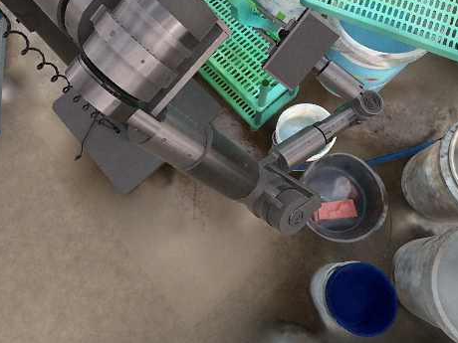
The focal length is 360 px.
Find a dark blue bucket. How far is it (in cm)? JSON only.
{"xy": [365, 302], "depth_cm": 107.3}
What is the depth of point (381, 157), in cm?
123.6
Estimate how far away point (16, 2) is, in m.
0.515
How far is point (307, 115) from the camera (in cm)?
122.5
